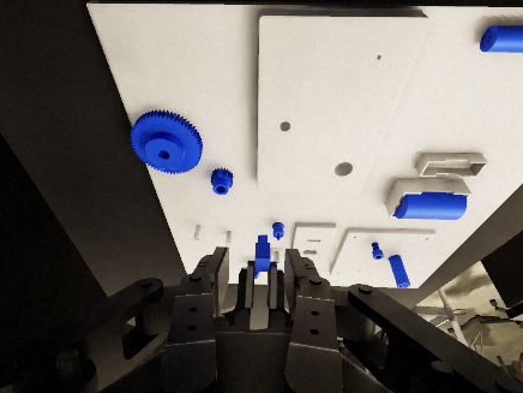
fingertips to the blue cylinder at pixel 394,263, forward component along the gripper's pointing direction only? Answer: about 208 millimetres
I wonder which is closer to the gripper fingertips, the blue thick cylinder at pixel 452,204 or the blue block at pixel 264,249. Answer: the blue block
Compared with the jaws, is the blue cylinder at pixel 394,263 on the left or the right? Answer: right
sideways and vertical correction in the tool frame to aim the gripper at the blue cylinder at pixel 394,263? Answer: 181 millimetres to the right / 89 millimetres down
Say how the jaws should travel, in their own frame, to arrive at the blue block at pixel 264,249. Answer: 5 millimetres to the right / 17 millimetres down / 71 millimetres forward
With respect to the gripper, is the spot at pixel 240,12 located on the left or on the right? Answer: left
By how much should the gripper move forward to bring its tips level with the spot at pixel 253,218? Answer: about 187 millimetres
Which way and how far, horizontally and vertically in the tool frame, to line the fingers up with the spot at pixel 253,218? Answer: 7 millimetres to the left / 21 millimetres down
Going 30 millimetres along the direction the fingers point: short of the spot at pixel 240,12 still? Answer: yes
